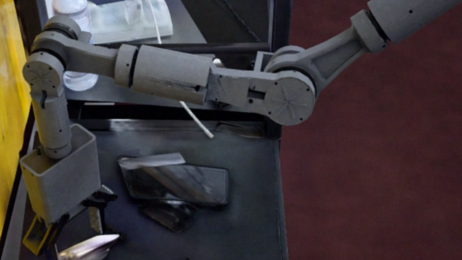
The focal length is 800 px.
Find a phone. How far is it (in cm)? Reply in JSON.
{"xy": [209, 181], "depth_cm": 128.2}
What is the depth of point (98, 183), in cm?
108.8
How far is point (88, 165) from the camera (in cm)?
104.9
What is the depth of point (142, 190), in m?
1.271
